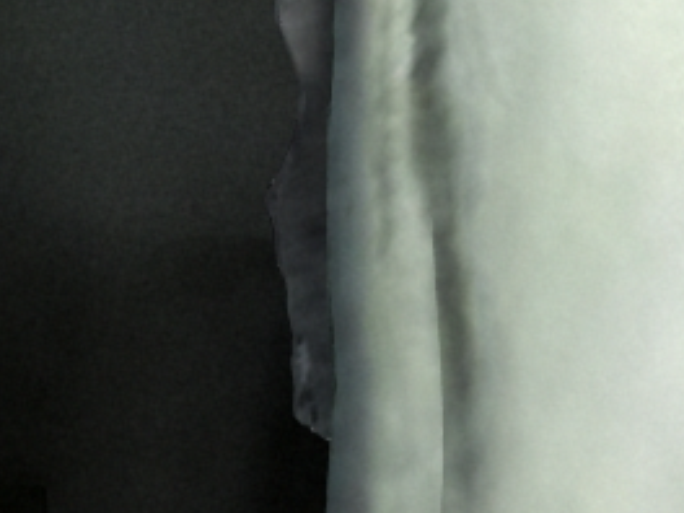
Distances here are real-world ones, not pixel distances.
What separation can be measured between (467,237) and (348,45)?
0.030 metres

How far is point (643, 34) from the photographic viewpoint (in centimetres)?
9.4

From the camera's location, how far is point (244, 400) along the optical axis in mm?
873

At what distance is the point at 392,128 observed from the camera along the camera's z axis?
9.1cm

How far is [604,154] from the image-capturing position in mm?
91

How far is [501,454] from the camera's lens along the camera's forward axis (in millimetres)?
81

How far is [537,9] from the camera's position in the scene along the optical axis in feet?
0.300

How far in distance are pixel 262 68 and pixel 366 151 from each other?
847mm

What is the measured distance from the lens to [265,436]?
87.2cm

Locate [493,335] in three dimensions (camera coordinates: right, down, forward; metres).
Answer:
(0.016, 0.009, 0.085)

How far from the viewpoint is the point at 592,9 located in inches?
3.65

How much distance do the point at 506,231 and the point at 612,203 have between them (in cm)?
1.4

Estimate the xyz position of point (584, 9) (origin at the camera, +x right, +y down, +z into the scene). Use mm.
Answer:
(31, -31, 92)

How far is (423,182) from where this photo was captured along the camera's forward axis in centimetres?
9.0

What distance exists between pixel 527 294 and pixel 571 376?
0.011 metres

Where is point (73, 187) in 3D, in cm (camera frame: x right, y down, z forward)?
(-31.0, -7.1, 87.4)

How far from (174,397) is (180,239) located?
178 mm
